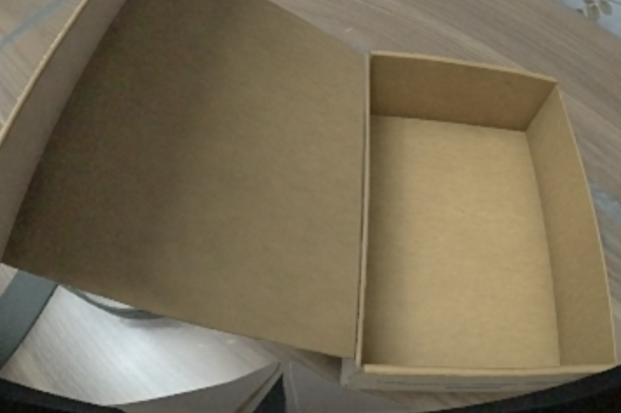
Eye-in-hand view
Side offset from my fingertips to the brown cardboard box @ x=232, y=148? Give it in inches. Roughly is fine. left by 1 in
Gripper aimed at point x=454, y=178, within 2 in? no
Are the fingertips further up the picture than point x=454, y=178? no
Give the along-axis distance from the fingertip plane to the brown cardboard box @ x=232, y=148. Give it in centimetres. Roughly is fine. 11 cm
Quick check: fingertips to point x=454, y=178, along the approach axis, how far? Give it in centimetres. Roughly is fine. 20 cm
